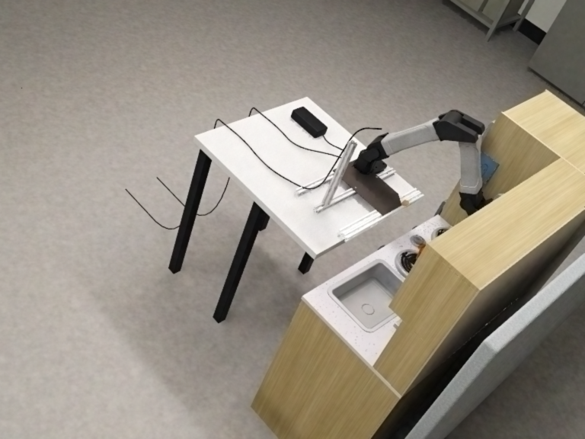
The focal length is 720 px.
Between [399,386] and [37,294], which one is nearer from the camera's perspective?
[399,386]

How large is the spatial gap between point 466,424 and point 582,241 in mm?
1460

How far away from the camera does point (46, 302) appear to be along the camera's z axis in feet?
8.222

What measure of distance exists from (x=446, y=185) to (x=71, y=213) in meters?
1.853

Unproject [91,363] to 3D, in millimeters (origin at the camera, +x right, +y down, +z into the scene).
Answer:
(-663, 477, 2393)

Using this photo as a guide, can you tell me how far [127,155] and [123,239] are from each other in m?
0.497

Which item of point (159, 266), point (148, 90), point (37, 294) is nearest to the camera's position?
point (37, 294)

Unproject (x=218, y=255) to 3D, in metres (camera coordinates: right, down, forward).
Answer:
(-0.296, 0.144, 2.889)

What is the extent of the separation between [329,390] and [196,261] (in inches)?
36.55

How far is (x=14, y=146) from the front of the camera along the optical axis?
2982 millimetres

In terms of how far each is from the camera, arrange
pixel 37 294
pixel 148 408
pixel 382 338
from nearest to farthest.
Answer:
pixel 382 338
pixel 148 408
pixel 37 294

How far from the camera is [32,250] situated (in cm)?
264.4

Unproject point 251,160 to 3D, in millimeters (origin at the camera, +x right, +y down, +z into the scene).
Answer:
(-131, -189, 2323)

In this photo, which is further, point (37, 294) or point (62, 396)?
point (37, 294)

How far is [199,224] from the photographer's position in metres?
2.980

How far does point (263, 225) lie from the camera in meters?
3.036

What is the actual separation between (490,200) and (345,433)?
836 mm

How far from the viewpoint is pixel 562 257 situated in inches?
96.37

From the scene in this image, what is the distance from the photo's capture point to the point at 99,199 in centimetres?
291.5

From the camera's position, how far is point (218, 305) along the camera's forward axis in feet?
8.573

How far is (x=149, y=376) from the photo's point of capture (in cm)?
242.2

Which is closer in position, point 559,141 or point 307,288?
point 559,141

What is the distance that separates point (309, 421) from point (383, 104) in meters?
2.245
